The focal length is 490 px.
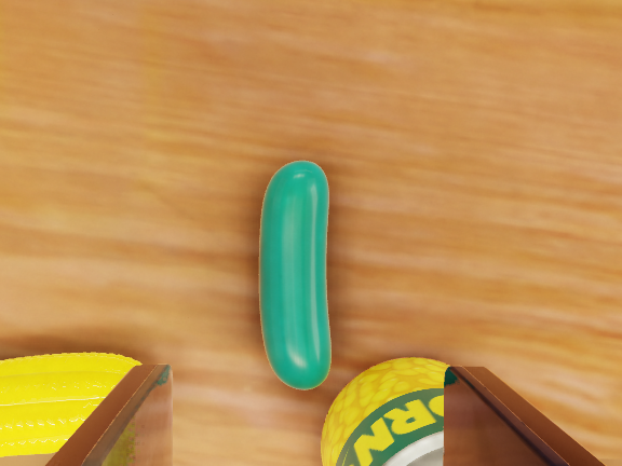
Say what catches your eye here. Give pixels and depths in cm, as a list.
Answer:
- green cucumber toy (292, 232): 14.7 cm

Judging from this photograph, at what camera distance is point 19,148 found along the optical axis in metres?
0.159

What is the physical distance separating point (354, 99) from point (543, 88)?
6.5cm

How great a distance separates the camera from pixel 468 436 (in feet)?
0.248

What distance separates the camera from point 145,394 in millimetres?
67

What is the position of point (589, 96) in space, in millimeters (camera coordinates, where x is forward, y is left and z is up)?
(175, -95, 47)

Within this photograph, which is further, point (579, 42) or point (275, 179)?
point (579, 42)

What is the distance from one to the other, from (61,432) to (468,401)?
11.6cm

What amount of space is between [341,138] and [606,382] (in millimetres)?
129

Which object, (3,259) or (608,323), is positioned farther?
(608,323)

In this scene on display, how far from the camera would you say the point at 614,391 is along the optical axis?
7.20 inches

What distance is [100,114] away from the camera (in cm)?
16.0

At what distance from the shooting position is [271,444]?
17.3 centimetres

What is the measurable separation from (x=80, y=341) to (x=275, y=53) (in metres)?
0.120

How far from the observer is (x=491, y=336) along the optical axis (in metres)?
0.178

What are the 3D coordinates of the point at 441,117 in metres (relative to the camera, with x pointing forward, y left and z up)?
(0.171, -0.044, 0.040)

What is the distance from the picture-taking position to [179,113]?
0.163 metres
